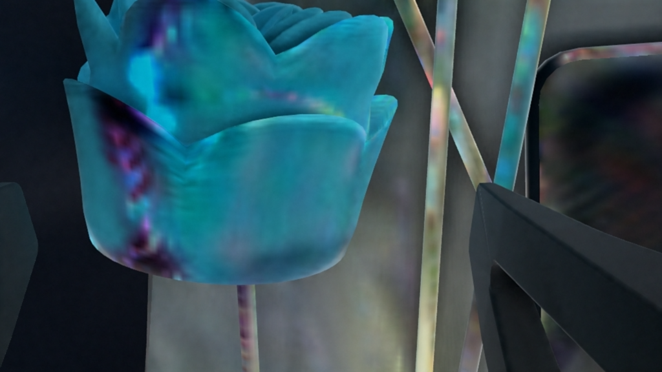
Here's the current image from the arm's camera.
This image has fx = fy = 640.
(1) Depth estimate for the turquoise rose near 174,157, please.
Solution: 0.098 meters.
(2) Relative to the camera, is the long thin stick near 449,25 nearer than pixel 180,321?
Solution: Yes.
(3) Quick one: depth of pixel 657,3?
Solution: 0.139 meters.
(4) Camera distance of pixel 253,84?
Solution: 0.097 meters.
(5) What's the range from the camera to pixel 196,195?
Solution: 0.100 meters.
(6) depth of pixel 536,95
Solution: 0.137 meters.
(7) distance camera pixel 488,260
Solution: 0.100 meters.
